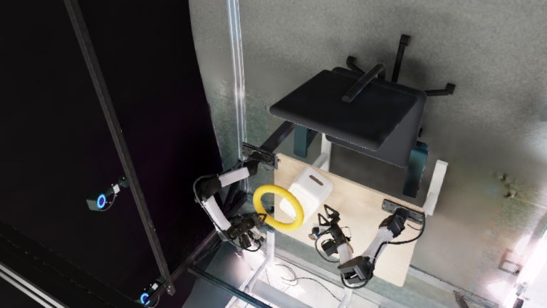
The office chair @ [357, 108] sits 1.82 m from the camera.
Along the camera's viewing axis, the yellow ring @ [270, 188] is 2.32 m out.
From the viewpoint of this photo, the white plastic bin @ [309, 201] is 2.32 m away.
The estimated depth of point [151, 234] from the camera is 2.90 m.
